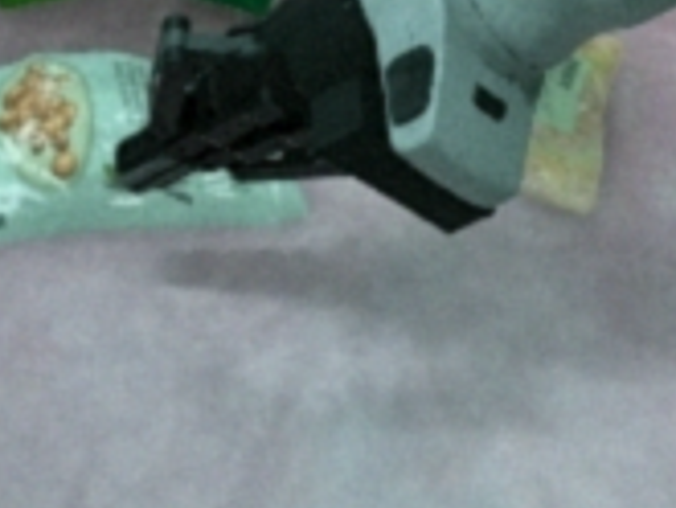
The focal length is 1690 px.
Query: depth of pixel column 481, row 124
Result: 26.3 in
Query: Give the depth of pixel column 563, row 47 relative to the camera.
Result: 26.6 in
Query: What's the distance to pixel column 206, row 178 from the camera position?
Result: 35.2 in
